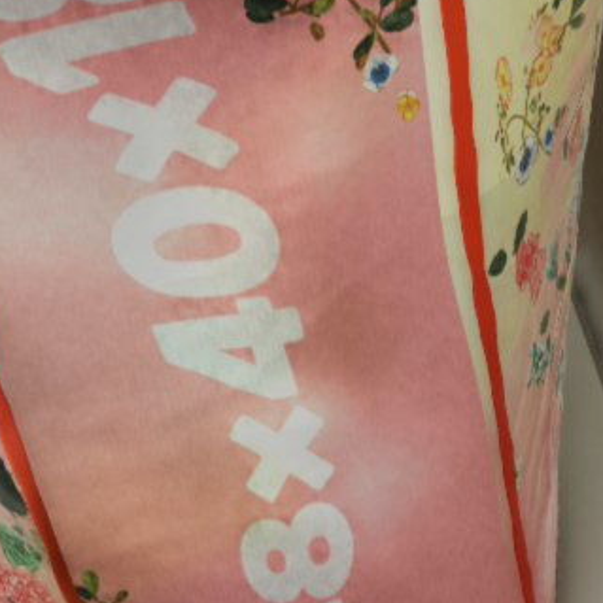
- How far off is point [121, 38] from whoever took this picture in millimetres?
- Looks like 940 millimeters.
- What depth does the camera see the floral bag at [271, 103] at in millimetres?
- It's 964 millimeters away.
- distance from camera to point [588, 462] in millimetres?
- Around 1230 millimeters.
- Give the 3D distance separating the floral bag at [271, 103] and point [484, 539]. Measure in millimetres.
- Roughly 216 millimeters in a straight line.
- Not the pixel distance, the real one: how far is point [180, 150] from point [539, 344] in millimetres?
- Just about 200 millimeters.
- Let me know the depth of point [180, 150]. Measure in millimetres.
- Roughly 971 millimeters.
